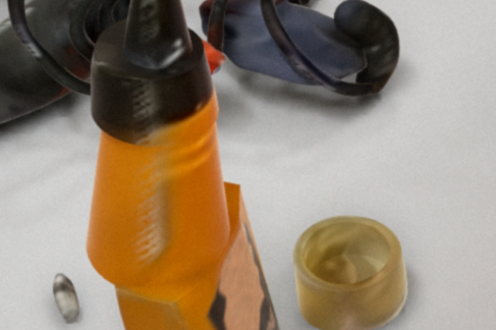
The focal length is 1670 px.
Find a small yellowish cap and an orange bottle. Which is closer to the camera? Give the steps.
Small yellowish cap: at (351, 289), depth: about 45.7 cm
Orange bottle: at (203, 243), depth: about 39.6 cm
Depths: 39.6 < 45.7
Closer: orange bottle
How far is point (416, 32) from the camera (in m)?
0.57
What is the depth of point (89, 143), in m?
0.55
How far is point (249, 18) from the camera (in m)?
0.55
